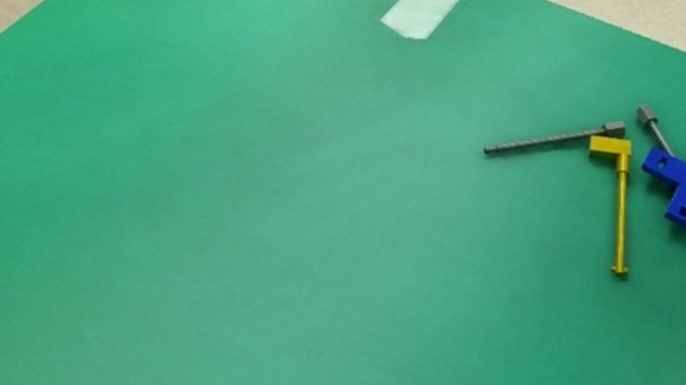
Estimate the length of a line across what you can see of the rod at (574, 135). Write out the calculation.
Real span ≈ 11.7 cm
Opposite edges: (484, 148), (624, 128)
Apparent span = √((624 - 484)² + (148 - 128)²) = 141 px
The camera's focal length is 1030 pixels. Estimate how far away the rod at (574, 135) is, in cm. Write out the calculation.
Depth = focal length × real span / apparent span = 1030 × 11.7 / 141 = 85.5 cm
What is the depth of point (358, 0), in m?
0.93
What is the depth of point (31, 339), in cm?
67.3
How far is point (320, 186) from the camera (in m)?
0.78
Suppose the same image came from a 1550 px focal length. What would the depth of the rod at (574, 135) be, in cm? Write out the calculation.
Depth = focal length × real span / apparent span = 1550 × 11.7 / 141 = 128.6 cm
